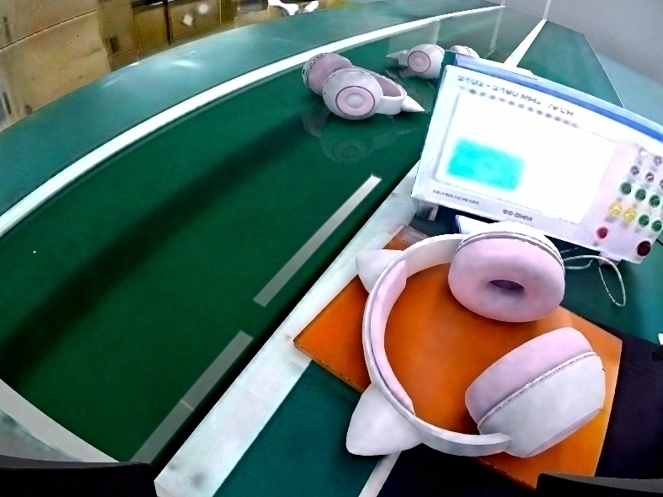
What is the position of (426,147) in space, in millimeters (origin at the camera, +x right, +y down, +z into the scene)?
(90, -97, 341)

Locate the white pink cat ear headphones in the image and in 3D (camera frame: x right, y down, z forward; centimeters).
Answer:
(500, 264), at (12.6, 1.2, 25.8)

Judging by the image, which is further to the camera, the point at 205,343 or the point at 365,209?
the point at 365,209

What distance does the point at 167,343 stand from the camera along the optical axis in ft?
0.978

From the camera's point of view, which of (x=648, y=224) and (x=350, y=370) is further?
(x=648, y=224)

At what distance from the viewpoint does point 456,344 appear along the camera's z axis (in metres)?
0.291

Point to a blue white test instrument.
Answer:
(547, 186)

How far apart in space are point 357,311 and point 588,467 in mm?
236

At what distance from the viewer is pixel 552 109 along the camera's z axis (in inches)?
10.98

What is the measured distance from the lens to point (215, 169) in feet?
1.586

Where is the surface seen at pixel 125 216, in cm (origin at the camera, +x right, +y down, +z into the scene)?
(-25.4, -3.8, 41.1)

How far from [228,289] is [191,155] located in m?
0.262

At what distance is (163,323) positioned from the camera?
1.022 ft

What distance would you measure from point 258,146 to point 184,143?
0.121m

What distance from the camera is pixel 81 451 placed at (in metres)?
0.115

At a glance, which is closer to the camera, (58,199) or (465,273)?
(465,273)

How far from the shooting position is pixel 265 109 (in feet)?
2.048

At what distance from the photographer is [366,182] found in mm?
474

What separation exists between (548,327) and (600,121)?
0.660ft
